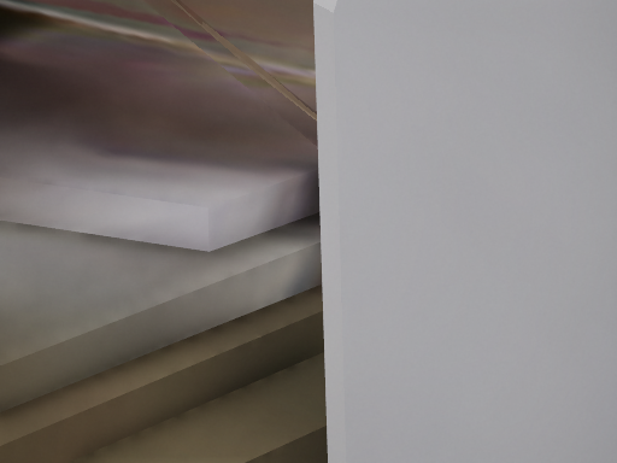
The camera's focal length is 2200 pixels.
Which lies at a shorter distance from the camera: pixel [140, 323] or pixel [274, 60]?
That's pixel [140, 323].
Distance of pixel [231, 56] from the lens?
Its depth is about 57.4 cm.
Estimate the distance from the camera to pixel [40, 350].
Somewhere near 47.8 cm.
I'd like to know the distance between pixel [40, 350] and pixel [265, 258].
Around 6.1 cm.
